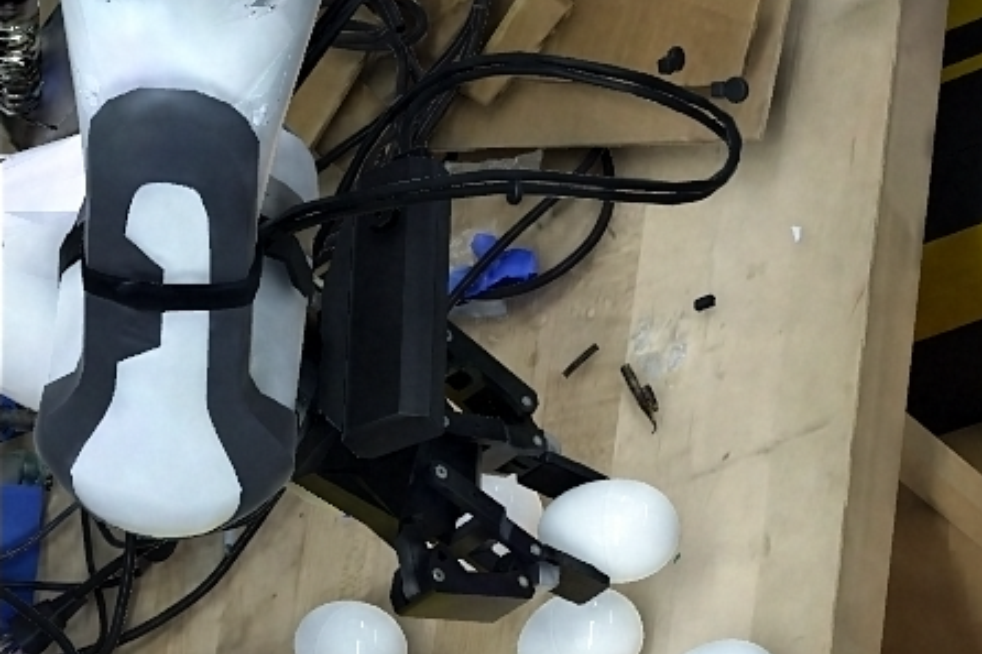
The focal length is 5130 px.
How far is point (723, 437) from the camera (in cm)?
234.9
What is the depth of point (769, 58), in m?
2.400
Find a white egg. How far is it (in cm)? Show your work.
Location: (610, 533)
Edge pixels: (561, 494), (671, 557)
Size in pixels = sqrt((671 - 561)^2 + (557 - 494)^2) = 127 px
Physical size ≈ 5.5 cm
Depth = focal length * physical size / size in pixels = 5130 * 5.5 / 127 = 222.2 cm
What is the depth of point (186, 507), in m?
1.971
